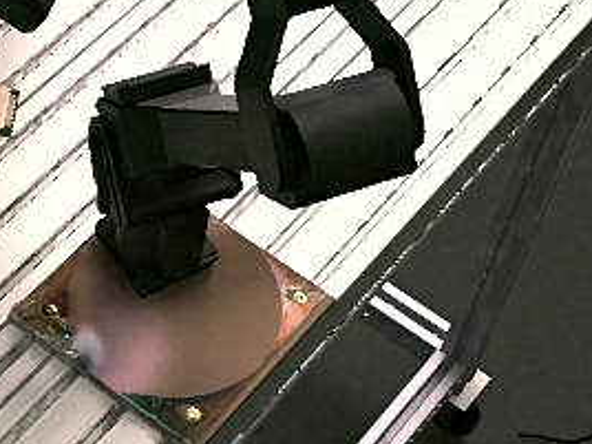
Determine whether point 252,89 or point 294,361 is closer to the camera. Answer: point 252,89
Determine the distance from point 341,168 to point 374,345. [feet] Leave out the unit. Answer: 4.3
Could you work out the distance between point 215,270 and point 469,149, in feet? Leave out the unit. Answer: 0.8
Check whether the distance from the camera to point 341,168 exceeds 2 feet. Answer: yes
